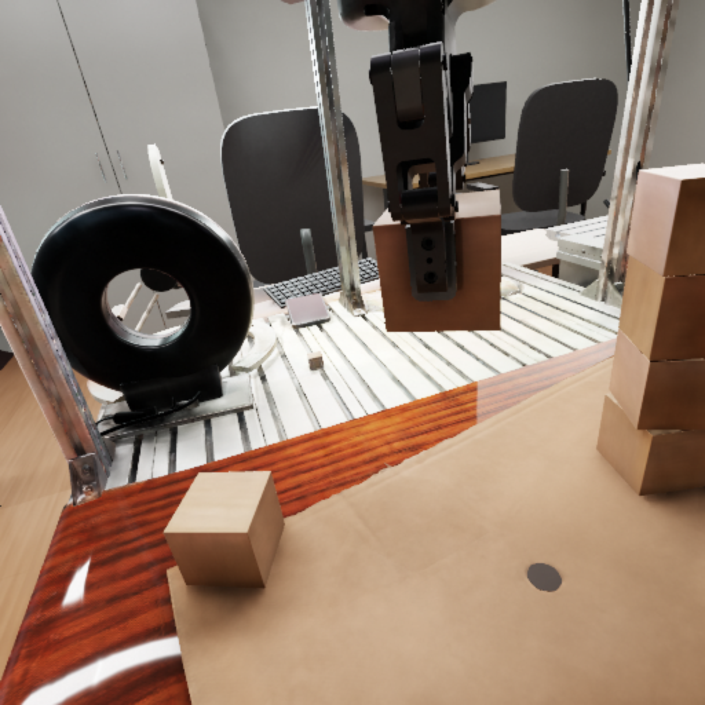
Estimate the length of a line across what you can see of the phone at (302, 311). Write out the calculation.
Physical span ≈ 7.0 cm
Opposite edges: (289, 315), (326, 306)
Span in the image = √((326 − 289)² + (315 − 306)²) = 38 px
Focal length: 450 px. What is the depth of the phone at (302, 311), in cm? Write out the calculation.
Distance = focal length × physical span / span in the image = 450 × 7.0 / 38 = 82.9 cm
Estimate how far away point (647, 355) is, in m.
0.313
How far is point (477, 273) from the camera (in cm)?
21.7
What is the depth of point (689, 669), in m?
0.247
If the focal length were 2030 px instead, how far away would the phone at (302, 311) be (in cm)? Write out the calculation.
Distance = focal length × physical span / span in the image = 2030 × 7.0 / 38 = 373.9 cm
